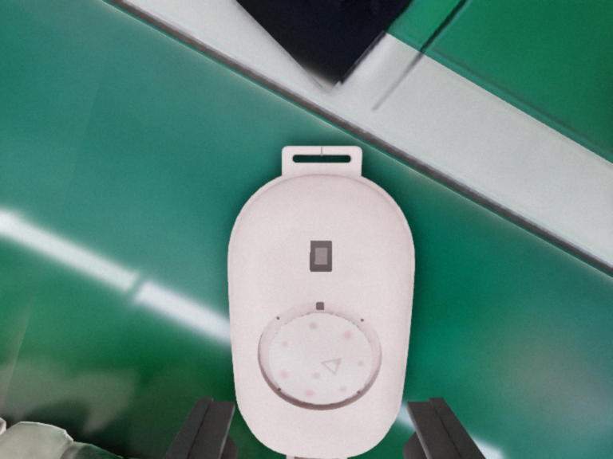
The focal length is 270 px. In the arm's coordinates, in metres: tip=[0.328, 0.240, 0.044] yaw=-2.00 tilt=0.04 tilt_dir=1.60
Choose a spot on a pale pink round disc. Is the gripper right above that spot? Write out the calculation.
Pale pink round disc: pixel (306, 349)
Going straight down, the gripper lands at: (319, 353)
Offset right in the picture ≈ -0.006 m
Offset up in the picture ≈ 0.002 m
Picture right, in the arm's axes = (cos(yaw), sin(yaw)) = (cos(-2.00), sin(-2.00)) = (-0.416, -0.909)
Picture up, in the arm's axes = (-sin(yaw), cos(yaw)) = (0.909, -0.416)
Move = offset right × picture right + offset up × picture up = -0.006 × (-0.416, -0.909) + 0.002 × (0.909, -0.416) = (0.004, 0.005) m
Goal = tip + move = (0.328, 0.240) + (0.004, 0.005) = (0.332, 0.245) m
Length of the move = √(0.004² + 0.005²) = 0.006 m
Lined up (within 0.02 m)? 0.006 < 0.02, so yes
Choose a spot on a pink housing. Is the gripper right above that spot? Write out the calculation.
Pink housing: pixel (346, 236)
Going straight down, the gripper lands at: (319, 353)
Offset right in the picture ≈ 0.011 m
Offset up in the picture ≈ 0.056 m
Picture right, in the arm's axes = (cos(yaw), sin(yaw)) = (cos(-2.00), sin(-2.00)) = (-0.416, -0.909)
Picture up, in the arm's axes = (-sin(yaw), cos(yaw)) = (0.909, -0.416)
Move = offset right × picture right + offset up × picture up = 0.011 × (-0.416, -0.909) + 0.056 × (0.909, -0.416) = (0.046, -0.033) m
Goal = tip + move = (0.328, 0.240) + (0.046, -0.033) = (0.374, 0.207) m
Length of the move = √(0.046² + (-0.033)²) = 0.057 m
Lined up (within 0.02 m)? 0.057 ≥ 0.02, so no
